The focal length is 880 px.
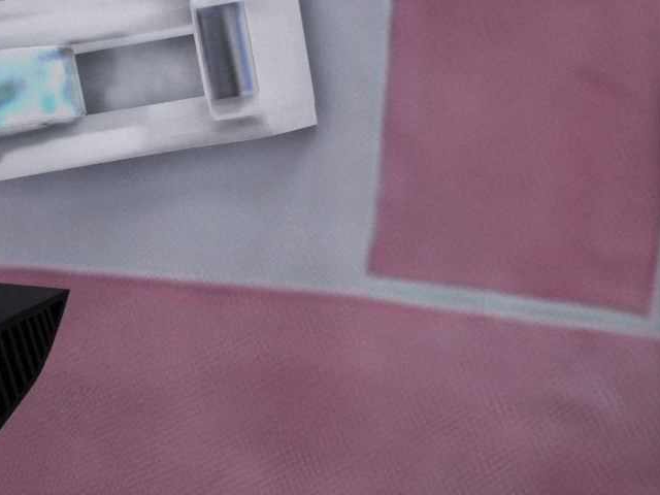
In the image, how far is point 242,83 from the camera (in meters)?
0.21

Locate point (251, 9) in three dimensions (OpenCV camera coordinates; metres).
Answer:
(-0.019, -0.059, 0.216)

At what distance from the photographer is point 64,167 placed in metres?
0.23

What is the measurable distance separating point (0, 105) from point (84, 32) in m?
0.03

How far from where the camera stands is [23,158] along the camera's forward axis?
0.23 m

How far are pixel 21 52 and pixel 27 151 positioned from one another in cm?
2.6

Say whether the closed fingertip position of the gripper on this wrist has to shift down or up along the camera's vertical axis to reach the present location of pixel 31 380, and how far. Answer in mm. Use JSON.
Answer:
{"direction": "down", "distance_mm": 51}

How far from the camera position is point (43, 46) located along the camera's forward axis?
0.719 ft

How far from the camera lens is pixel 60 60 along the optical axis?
8.80 inches

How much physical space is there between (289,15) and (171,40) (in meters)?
0.04

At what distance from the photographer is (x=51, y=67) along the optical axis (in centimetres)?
22.0

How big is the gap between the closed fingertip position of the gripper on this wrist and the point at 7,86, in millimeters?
35

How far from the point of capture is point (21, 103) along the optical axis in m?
0.21

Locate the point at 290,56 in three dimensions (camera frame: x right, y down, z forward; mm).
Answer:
(-11, -52, 240)

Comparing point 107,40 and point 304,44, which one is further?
point 304,44

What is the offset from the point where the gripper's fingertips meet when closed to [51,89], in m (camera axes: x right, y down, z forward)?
(-0.006, -0.014, 0.037)

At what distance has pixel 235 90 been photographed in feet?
0.70

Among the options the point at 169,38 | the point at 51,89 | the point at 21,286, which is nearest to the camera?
the point at 21,286

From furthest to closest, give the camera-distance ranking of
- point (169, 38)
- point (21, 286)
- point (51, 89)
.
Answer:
point (169, 38) → point (51, 89) → point (21, 286)

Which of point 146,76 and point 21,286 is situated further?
point 146,76

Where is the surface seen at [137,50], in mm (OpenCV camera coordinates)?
(-56, -58, 257)

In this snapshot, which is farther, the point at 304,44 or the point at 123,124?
the point at 304,44

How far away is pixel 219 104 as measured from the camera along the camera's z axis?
21.6cm

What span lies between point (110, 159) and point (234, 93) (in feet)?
0.14
